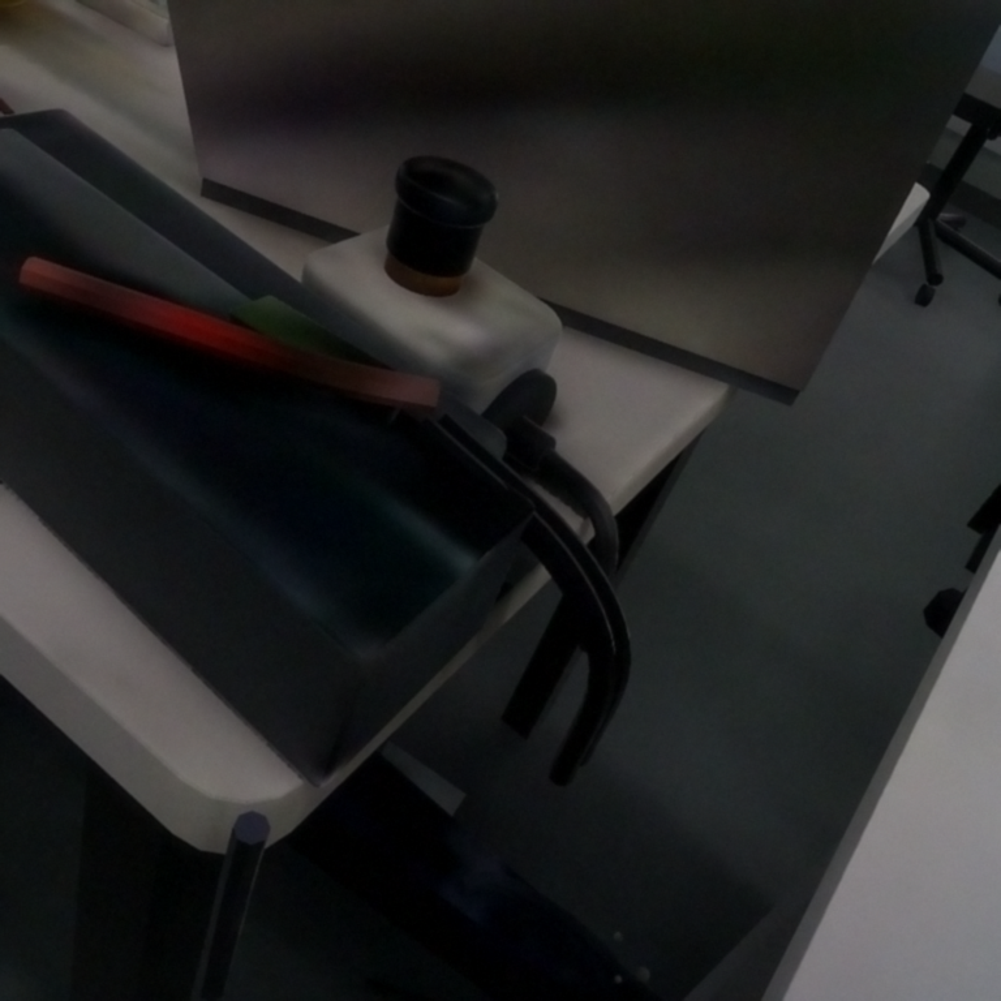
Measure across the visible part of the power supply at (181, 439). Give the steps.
Actual span ~ 8.7 cm
Opposite edges: (73, 550), (304, 315)
Span in the image = sqrt((304 - 73)**2 + (550 - 315)**2) = 330 px
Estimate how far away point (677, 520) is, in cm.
160.2
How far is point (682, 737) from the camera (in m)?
1.266
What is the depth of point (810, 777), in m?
1.281
